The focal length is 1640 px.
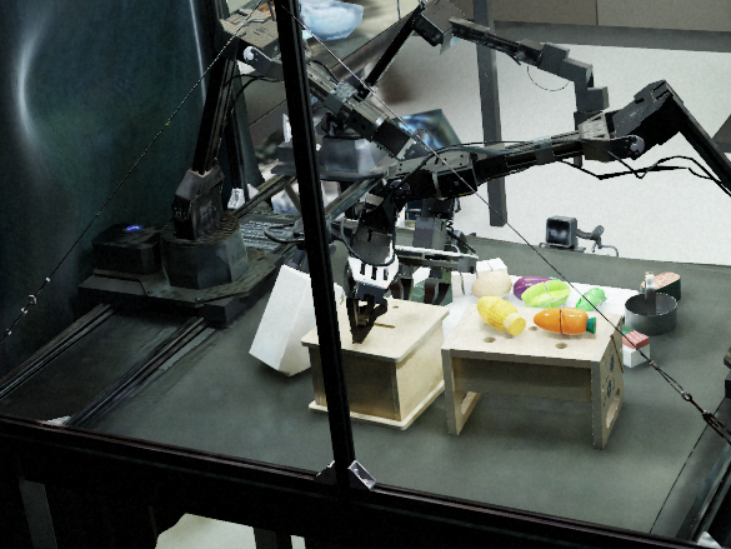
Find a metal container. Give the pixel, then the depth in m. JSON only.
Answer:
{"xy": [657, 325], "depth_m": 2.320}

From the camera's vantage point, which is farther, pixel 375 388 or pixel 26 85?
pixel 26 85

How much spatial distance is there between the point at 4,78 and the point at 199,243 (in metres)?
0.385

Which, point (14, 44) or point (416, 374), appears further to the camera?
point (14, 44)

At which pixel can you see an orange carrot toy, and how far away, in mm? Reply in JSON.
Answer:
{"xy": [570, 325], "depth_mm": 2063}

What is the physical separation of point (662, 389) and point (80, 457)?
78.7 centimetres

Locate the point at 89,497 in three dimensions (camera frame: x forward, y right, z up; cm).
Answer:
(268.9, -45.1, -36.3)

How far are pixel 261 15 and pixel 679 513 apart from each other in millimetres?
942

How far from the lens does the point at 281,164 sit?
3.010 metres

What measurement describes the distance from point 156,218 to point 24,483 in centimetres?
60.0

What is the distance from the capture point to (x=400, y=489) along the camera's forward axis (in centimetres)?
200.4

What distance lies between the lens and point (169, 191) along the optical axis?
2768 mm

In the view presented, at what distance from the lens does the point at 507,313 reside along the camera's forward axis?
208.9cm

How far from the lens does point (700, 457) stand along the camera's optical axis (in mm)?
2035

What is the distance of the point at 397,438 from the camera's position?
2.149m

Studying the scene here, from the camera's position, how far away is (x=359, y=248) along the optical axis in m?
2.109

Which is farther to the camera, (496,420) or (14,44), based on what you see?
(14,44)

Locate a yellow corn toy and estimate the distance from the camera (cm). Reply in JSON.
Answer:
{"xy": [511, 323], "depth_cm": 207.8}

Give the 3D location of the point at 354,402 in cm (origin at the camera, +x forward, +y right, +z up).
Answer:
(219.3, -1.5, -17.0)

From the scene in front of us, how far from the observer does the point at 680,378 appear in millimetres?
2213
